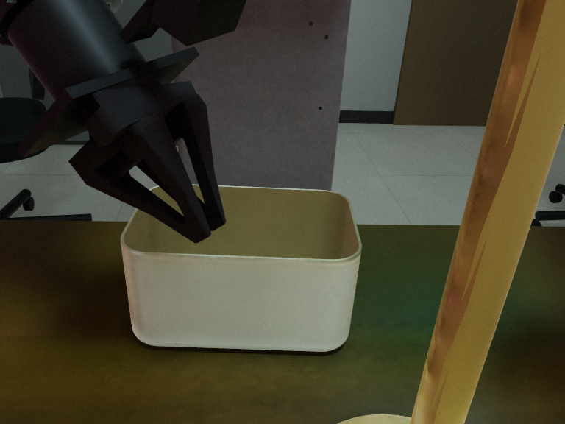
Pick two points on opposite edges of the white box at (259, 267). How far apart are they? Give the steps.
Physical size ≈ 15.9 cm
Endpoints: (123, 263), (358, 271)
Size in the image = √((358 - 123)² + (271 - 263)²) = 235 px
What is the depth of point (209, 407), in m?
0.325
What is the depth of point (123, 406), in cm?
32.3
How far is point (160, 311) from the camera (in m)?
0.347
